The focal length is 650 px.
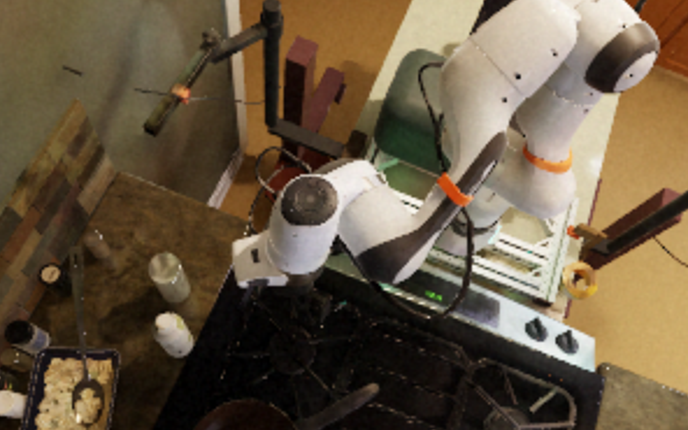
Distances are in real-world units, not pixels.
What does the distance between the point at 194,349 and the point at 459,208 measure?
65.3 cm

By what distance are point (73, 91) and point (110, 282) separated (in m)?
0.39

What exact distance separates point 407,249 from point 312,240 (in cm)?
12.2

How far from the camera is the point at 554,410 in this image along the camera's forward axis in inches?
51.02

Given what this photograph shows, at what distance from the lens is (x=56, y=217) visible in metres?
1.18

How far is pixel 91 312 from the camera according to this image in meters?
1.26

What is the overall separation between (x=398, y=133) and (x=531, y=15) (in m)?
0.65

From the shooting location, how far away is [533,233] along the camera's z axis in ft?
5.00

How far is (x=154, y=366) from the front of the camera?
4.079ft

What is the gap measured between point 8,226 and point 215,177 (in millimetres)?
1186

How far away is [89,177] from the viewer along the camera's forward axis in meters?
1.25

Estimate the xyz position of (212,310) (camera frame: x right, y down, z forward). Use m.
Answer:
(-0.251, 0.182, 1.284)

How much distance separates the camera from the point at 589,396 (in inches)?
51.04

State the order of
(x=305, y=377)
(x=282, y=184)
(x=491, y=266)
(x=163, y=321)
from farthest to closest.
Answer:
(x=282, y=184) → (x=491, y=266) → (x=305, y=377) → (x=163, y=321)

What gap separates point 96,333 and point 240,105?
40.02 inches

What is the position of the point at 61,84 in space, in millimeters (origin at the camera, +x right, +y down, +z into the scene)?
(-442, -206, 1045)

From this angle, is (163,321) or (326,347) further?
(326,347)

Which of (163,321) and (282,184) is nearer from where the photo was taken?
(163,321)

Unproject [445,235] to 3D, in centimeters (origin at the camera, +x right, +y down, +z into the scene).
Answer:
(21.7, 4.4, 138.8)

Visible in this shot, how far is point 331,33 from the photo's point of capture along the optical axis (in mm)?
2634

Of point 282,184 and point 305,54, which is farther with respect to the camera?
point 282,184

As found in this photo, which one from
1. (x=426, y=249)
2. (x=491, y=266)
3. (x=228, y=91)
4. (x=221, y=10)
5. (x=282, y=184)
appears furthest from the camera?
(x=282, y=184)

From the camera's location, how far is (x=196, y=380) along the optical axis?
1.23 meters
